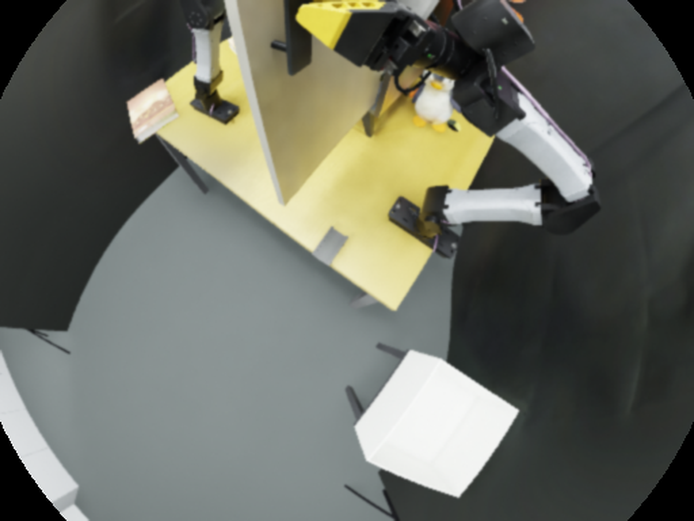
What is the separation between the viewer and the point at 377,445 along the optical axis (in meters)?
0.542

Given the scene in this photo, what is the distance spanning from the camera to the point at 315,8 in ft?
0.415

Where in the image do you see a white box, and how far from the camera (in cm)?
(439,414), 78.4 cm

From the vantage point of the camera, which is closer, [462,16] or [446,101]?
[462,16]

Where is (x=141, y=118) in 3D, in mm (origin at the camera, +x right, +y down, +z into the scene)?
(-721, -497, 631)

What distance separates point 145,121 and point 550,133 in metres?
1.077

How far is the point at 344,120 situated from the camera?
490 mm

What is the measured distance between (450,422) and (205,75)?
4.425 feet

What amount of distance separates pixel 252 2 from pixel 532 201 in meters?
0.472

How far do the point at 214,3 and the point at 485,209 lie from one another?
0.709 m

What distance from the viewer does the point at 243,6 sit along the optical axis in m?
0.124

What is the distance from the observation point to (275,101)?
259 millimetres

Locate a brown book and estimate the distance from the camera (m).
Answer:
(161,110), 0.643 m

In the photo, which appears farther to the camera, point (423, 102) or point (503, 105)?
point (423, 102)

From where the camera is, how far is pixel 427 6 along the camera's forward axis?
0.139 meters

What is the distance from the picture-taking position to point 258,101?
0.761 feet

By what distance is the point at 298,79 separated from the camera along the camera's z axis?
0.264m

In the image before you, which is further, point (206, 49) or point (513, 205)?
point (206, 49)

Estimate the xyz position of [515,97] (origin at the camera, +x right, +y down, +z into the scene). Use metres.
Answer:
(0.203, -0.196, 0.228)
